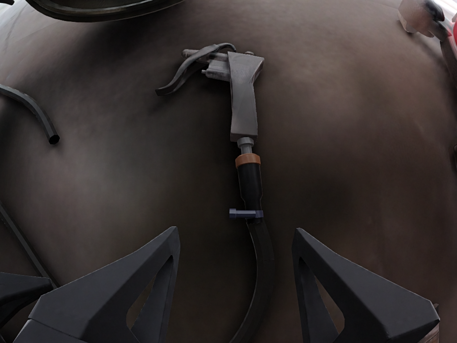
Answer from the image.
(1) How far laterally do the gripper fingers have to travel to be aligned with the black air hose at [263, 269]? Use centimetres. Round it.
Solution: Right by 2 cm.
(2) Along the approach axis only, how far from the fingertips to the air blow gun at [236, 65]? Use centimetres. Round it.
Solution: Roughly 15 cm.
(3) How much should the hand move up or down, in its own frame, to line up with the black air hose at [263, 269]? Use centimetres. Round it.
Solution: Down by 6 cm.
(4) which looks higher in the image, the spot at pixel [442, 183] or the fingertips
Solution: The spot at pixel [442, 183].
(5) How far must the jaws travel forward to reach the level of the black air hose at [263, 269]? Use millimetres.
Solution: Roughly 33 mm.
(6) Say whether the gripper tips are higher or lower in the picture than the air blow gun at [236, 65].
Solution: Lower.
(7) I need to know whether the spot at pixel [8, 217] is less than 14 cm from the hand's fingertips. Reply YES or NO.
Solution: NO.
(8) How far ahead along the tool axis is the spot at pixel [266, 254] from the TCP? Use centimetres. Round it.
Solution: Roughly 4 cm.
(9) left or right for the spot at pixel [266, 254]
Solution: Right.
